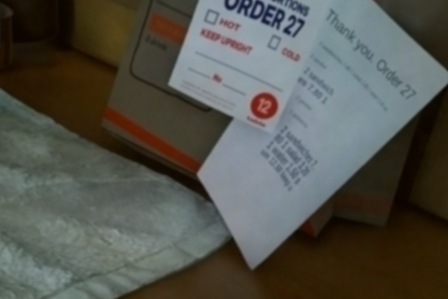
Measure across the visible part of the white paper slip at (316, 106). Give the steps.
Real size ≈ 12.1 cm
Endpoints: (218, 209), (396, 24)
Apparent size = sqrt((396 - 218)^2 + (209 - 24)^2) = 257 px
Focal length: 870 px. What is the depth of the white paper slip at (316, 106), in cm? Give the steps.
Depth = focal length * real size / apparent size = 870 * 12.1 / 257 = 41.0 cm
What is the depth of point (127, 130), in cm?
47.8
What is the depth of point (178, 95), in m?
0.461
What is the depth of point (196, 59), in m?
0.440
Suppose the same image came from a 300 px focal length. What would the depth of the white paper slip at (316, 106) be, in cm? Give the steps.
Depth = focal length * real size / apparent size = 300 * 12.1 / 257 = 14.1 cm
